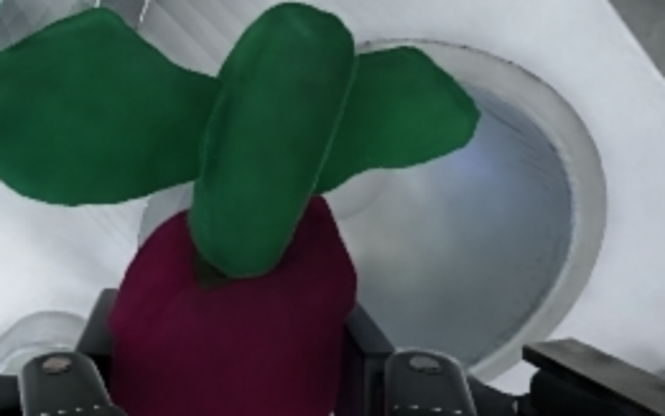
The image puts point <194, 44> at a depth of 7.7 inches.
The camera is separated from point <92, 213> by 8.7 inches.
From the lens, point <556, 218> is about 10.4 inches away.
Looking through the camera, point <416, 11> is about 8.1 inches away.
